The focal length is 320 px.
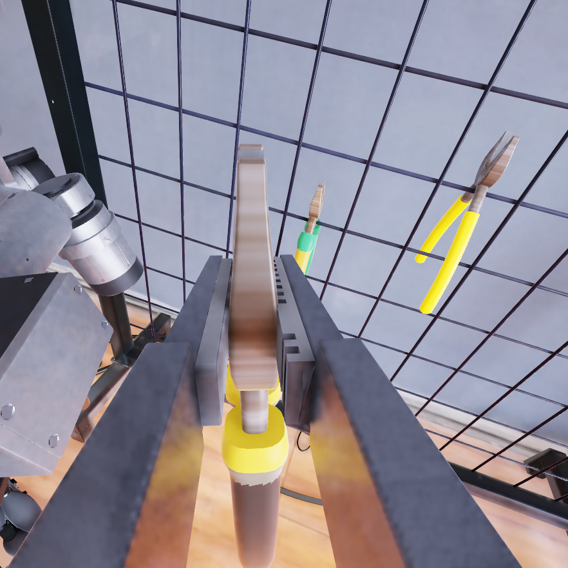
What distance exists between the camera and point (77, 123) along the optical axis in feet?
1.158

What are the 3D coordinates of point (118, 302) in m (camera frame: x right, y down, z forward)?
(-0.274, 0.036, 0.500)

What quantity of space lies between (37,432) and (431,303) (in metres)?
0.317

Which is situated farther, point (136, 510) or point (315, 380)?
point (315, 380)

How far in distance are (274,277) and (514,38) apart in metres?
0.305

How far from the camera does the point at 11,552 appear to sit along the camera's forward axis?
0.299 m

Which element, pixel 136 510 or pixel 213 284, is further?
pixel 213 284

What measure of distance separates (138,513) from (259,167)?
0.165 ft

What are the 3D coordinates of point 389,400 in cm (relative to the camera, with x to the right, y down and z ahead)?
(1.0, 1.2, 3.1)

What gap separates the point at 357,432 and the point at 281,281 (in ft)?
0.163

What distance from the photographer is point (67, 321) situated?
13.5 centimetres

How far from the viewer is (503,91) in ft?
0.900

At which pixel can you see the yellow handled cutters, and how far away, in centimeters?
[492, 168], 28.8 centimeters

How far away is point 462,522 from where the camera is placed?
2.0cm

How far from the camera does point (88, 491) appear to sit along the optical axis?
0.020 m

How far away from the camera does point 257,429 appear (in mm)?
94

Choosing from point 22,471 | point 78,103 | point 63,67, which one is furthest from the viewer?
point 78,103

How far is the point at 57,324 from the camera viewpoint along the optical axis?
128 mm
